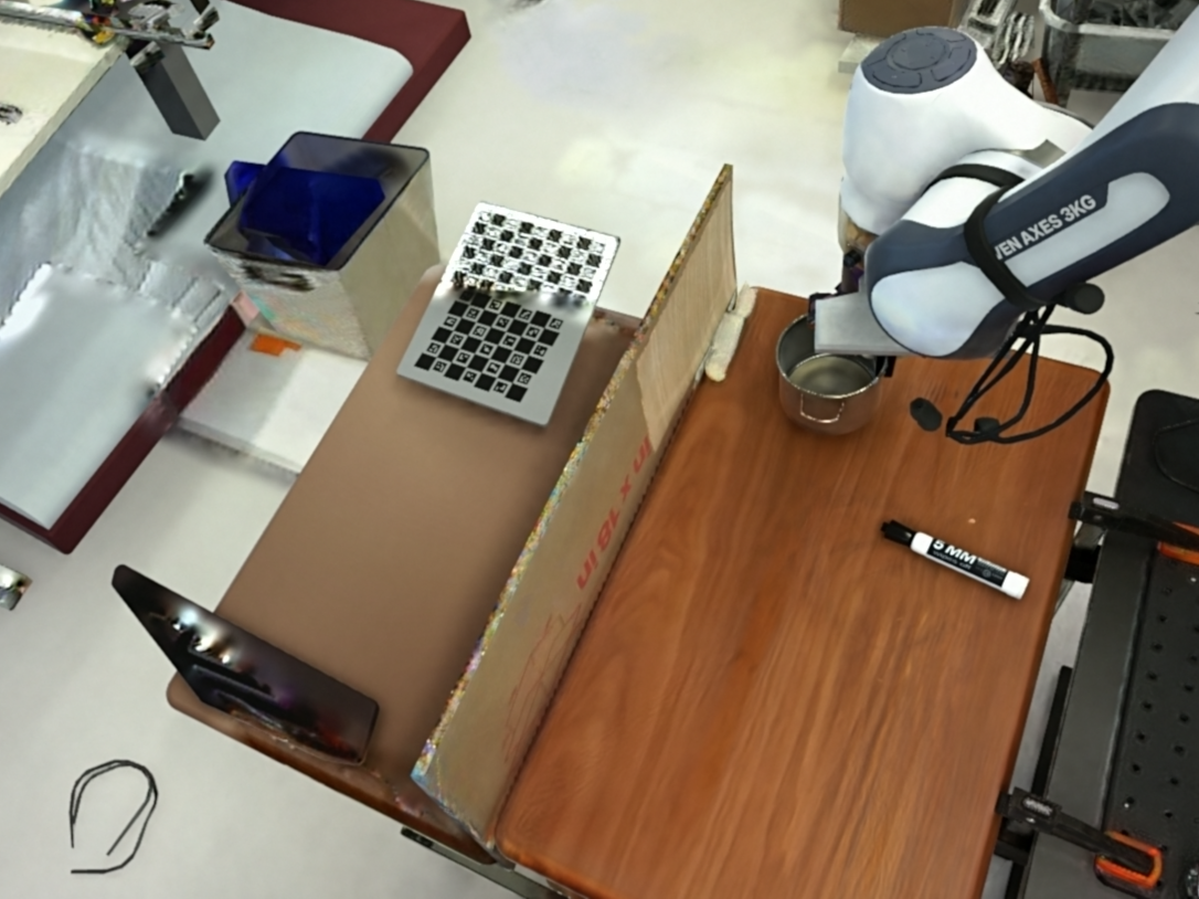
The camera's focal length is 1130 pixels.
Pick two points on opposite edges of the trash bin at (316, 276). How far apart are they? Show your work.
True size: about 41.4 cm
Edge pixels: (295, 337), (355, 138)
Apparent size = sqrt((355 - 295)^2 + (337 - 138)^2) = 208 px
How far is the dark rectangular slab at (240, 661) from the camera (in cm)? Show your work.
True size: about 8.1 cm
Edge pixels: (215, 709), (255, 635)
Apparent size = sqrt((255 - 215)^2 + (709 - 635)^2) = 84 px
Distance from the camera = focal length * true size / apparent size = 1130 * 8.1 / 84 = 109.0 cm
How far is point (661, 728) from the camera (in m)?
0.933
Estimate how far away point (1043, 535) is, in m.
0.961
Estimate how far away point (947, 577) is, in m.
0.957
